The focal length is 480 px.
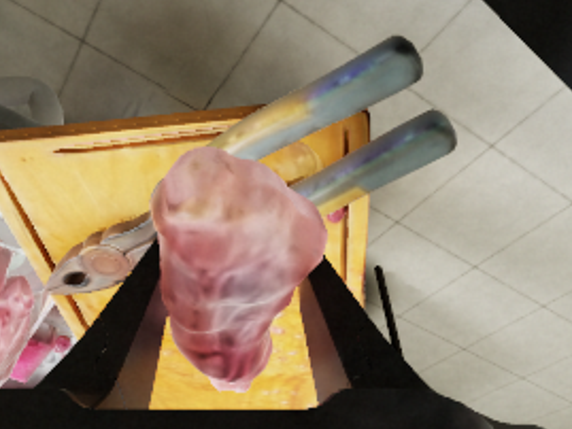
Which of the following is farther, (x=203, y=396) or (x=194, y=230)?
(x=203, y=396)

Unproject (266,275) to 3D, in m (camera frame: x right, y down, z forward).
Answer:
(-0.005, 0.014, 0.114)

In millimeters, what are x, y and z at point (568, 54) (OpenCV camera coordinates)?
(304, -178, 562)

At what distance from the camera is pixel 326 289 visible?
0.412 feet

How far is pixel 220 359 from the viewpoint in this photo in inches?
5.42

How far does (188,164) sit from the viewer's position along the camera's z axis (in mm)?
108

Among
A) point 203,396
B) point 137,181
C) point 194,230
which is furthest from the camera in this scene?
point 203,396

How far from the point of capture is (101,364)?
100 mm

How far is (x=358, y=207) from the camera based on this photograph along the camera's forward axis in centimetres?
23.2

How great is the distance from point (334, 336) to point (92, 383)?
0.053 meters

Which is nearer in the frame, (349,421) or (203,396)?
(349,421)

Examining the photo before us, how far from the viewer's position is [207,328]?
12.3cm

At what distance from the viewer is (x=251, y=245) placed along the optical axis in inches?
4.26

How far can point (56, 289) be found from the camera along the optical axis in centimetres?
25.0

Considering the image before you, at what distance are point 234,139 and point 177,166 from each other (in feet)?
0.257

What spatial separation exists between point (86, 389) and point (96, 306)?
7.90 inches

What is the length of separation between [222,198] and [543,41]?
622 millimetres
